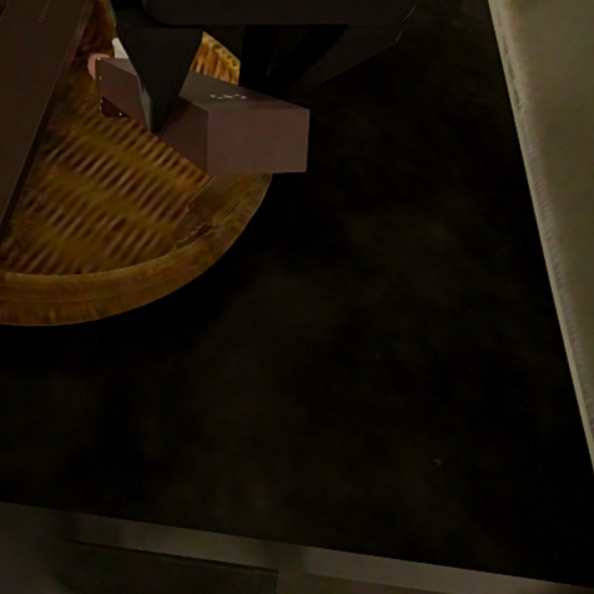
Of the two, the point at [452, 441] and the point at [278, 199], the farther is the point at [278, 199].
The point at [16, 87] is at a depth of 33.5 cm.
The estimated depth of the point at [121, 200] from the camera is 34.6 cm.
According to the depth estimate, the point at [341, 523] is 28.5 cm from the camera.
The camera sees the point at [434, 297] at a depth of 36.5 cm.
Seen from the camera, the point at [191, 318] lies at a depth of 32.4 cm.
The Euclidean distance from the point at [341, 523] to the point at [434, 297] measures 13.1 cm.
